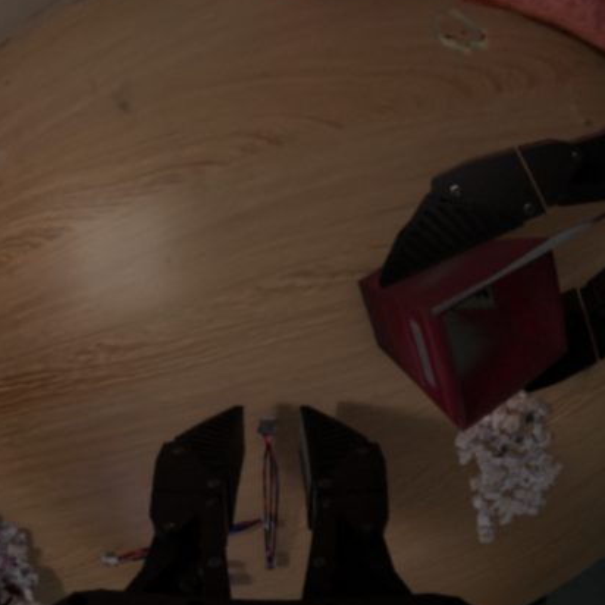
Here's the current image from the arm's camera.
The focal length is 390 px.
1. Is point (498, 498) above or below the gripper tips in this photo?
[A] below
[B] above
A
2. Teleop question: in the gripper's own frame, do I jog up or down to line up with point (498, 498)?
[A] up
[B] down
B
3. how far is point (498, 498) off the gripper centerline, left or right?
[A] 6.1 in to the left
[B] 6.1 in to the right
B
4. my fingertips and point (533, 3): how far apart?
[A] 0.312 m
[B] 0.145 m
A
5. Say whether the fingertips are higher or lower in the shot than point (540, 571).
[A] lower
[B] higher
B
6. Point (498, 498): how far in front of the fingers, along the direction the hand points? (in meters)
0.017 m.
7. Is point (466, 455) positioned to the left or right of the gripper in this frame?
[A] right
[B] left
A
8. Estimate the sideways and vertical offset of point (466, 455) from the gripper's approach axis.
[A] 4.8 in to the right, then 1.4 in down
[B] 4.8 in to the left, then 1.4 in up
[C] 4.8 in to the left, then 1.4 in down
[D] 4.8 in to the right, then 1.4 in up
A
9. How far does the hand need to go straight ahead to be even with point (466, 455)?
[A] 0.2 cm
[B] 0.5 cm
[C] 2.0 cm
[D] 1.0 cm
C
